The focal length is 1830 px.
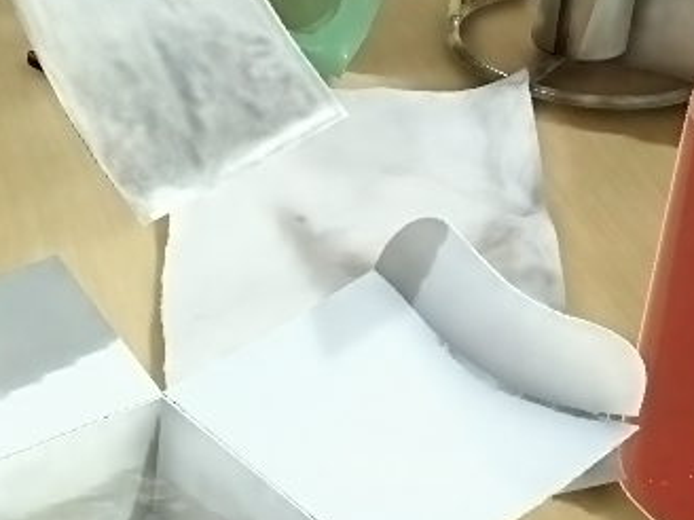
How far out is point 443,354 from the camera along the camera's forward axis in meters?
0.409

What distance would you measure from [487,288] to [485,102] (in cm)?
36.3

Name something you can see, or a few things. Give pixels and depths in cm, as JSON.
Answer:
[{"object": "open box", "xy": [348, 423], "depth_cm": 39.4}]

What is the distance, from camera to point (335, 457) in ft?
1.263

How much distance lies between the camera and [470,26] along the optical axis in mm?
847

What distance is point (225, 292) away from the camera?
0.628m

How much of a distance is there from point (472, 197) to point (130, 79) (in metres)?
0.369

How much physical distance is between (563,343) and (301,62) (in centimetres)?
8.2

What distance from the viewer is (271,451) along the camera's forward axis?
38.6cm

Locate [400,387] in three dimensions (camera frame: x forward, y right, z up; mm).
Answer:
(402, 12, -28)

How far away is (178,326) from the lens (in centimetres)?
59.9

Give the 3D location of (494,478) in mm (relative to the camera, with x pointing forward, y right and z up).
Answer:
(380, 30, -45)

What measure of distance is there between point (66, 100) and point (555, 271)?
338 millimetres

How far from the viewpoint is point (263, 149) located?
362 millimetres

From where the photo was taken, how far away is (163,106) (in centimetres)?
35.3
